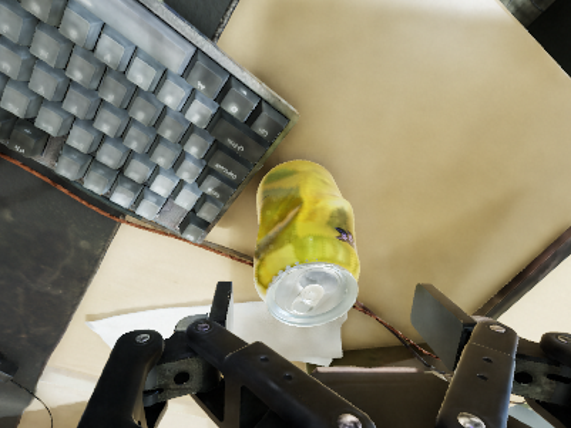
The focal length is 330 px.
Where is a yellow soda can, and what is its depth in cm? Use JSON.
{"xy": [313, 269], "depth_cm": 18.4}
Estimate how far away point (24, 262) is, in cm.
32.9
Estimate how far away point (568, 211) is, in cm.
30.4
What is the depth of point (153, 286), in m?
0.360
